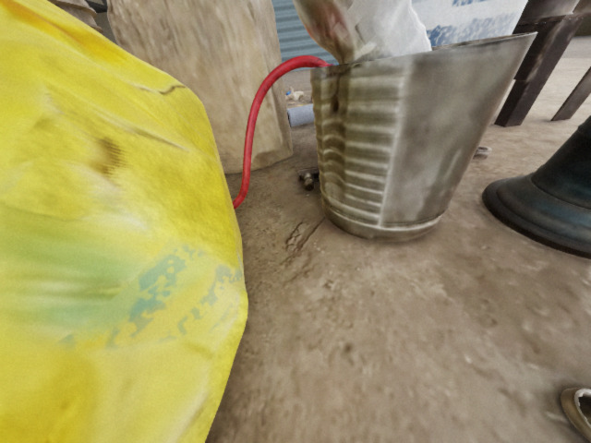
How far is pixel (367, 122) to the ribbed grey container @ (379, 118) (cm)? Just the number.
1.1
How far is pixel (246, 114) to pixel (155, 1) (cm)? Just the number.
15.5
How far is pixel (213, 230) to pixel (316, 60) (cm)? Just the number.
24.7
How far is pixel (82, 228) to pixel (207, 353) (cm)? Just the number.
8.9
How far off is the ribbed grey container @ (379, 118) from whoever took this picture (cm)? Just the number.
15.1
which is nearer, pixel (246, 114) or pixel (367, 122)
pixel (367, 122)
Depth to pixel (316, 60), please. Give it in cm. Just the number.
22.7
